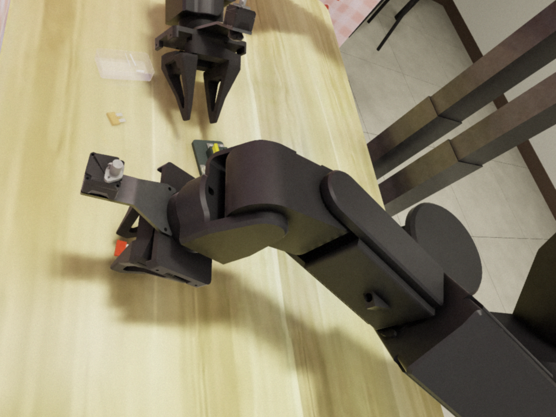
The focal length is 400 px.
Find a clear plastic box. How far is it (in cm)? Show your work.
Pixel: (105, 59)
Endpoints: (96, 62), (153, 68)
Apparent size = √((153 − 96)² + (68 − 62)²) = 57 px
Physical size ≈ 7.5 cm
Depth = focal length × physical size / apparent size = 400 × 7.5 / 57 = 52.6 cm
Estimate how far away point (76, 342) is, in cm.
37.6
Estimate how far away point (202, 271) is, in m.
0.356
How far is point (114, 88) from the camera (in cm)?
52.3
